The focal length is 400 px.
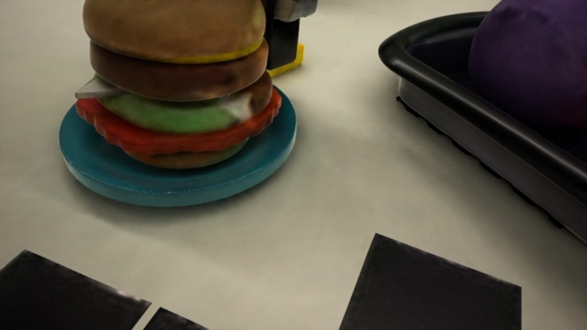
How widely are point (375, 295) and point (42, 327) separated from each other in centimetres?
9.8

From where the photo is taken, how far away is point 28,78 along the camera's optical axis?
0.702ft

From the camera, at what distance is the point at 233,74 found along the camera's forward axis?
0.450ft

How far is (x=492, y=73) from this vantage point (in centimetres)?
17.7

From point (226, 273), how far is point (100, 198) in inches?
2.38

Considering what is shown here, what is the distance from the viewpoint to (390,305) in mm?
124

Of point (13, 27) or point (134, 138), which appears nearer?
point (134, 138)

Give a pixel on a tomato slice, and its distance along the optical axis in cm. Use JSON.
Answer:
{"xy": [224, 138], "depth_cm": 14.2}

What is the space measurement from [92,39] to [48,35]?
0.521ft

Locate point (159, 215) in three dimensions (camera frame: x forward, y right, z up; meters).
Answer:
(0.146, -0.050, -0.019)

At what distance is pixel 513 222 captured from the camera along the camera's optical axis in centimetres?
15.5

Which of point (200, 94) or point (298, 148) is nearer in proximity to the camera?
point (200, 94)

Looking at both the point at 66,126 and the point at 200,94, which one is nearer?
the point at 200,94

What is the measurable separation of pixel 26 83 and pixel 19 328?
0.485 feet

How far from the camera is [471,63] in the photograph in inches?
7.66

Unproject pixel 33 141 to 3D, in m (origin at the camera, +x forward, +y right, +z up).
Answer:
(0.174, -0.114, 0.010)

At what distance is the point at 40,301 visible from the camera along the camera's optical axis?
0.118m

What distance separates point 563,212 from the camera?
0.484 feet
